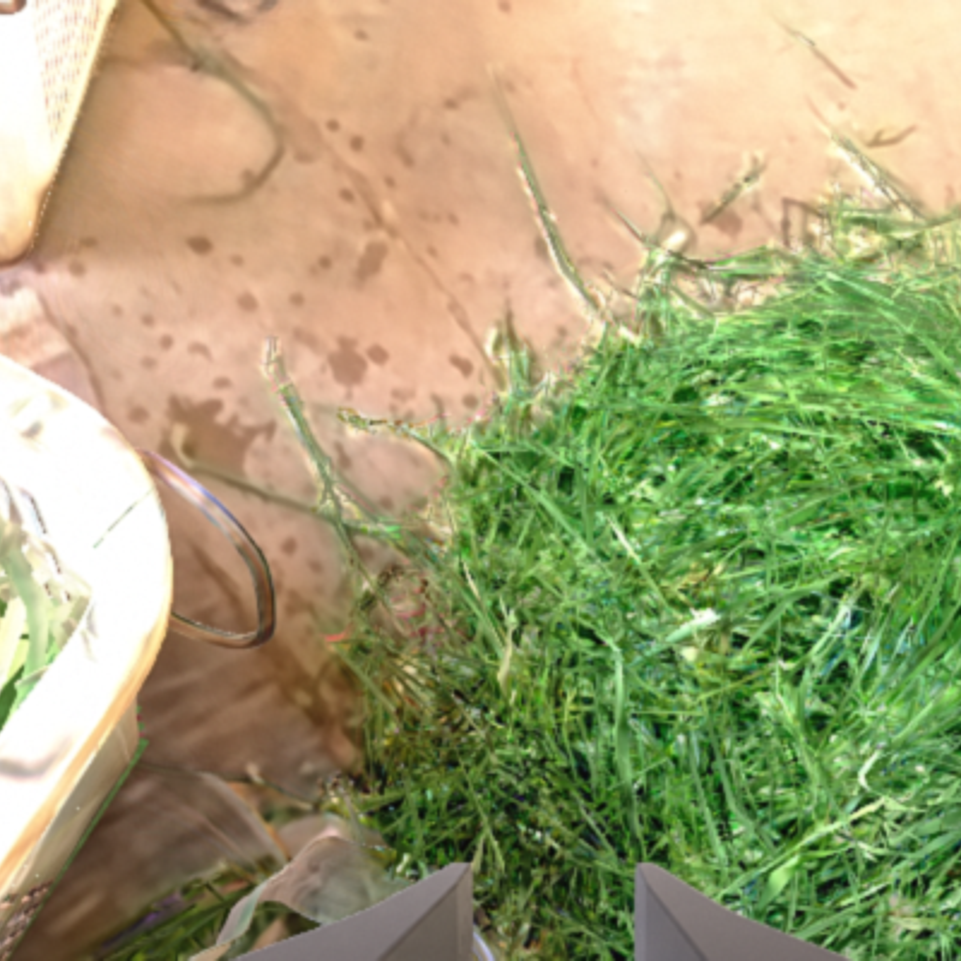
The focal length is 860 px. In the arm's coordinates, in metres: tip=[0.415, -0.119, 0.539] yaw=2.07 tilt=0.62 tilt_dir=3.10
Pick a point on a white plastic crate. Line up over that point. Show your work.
White plastic crate: pixel (82, 745)
Where the gripper would land: (300, 877)
Offset right in the picture ≈ -0.086 m
Offset up in the picture ≈ 0.037 m
Picture right, in the arm's axes = (cos(yaw), sin(yaw)) = (cos(2.07), sin(2.07)) = (-0.479, 0.878)
Picture up, in the arm's axes = (-sin(yaw), cos(yaw)) = (-0.878, -0.479)
Move = offset right × picture right + offset up × picture up = -0.086 × (-0.479, 0.878) + 0.037 × (-0.878, -0.479) = (0.009, -0.093) m
Target = tip + move = (0.415, -0.119) + (0.009, -0.093) = (0.424, -0.212) m
Length of the move = √(0.009² + (-0.093)²) = 0.093 m
Already lined up (within 0.02 m)? 0.093 ≥ 0.02, so no
